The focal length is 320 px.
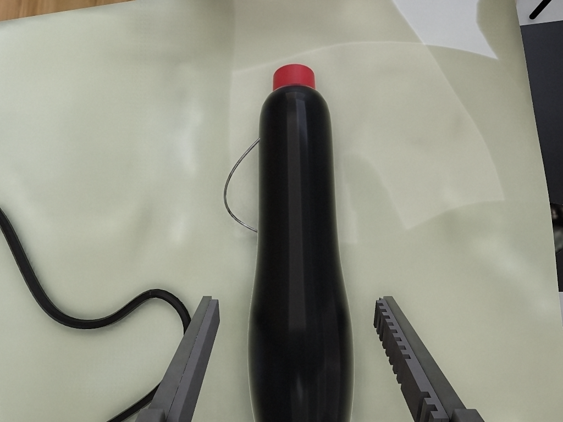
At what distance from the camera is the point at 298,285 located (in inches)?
4.89

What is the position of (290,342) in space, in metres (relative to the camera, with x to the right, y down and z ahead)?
(0.003, 0.049, 0.119)

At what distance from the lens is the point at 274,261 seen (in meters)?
0.130

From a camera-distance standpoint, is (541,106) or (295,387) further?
(541,106)

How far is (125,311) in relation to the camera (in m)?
0.170

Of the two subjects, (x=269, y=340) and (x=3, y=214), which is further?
(x=3, y=214)

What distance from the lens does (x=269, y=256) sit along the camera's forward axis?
0.132 m

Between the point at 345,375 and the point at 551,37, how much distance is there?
2.579 ft

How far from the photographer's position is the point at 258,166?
149mm

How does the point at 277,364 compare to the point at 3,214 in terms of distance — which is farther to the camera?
the point at 3,214

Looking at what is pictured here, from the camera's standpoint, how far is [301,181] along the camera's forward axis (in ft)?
0.439

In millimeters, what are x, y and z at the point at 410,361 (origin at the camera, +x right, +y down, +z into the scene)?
(40, 47, 99)

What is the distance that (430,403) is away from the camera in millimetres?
85

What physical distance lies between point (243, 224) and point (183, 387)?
0.084 metres

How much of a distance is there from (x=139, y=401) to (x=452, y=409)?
150 mm

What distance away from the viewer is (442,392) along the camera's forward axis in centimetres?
8.8

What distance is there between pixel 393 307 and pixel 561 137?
670 mm
